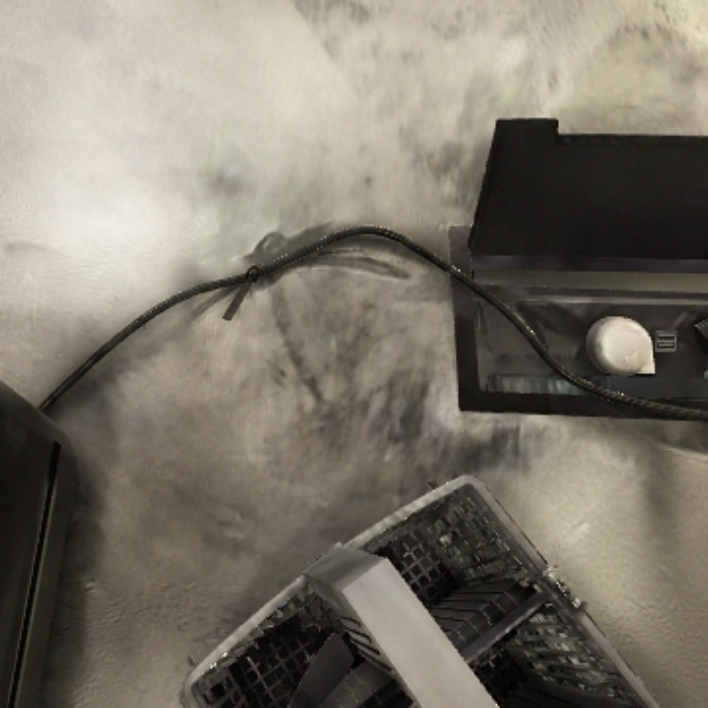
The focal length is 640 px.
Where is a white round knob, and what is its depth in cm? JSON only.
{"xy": [624, 343], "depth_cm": 42.7}
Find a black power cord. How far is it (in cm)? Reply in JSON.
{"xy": [579, 382], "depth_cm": 39.7}
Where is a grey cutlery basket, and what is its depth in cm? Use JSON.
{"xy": [465, 622], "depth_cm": 28.5}
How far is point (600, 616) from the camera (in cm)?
36.7
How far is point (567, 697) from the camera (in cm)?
30.0
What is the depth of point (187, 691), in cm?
24.9
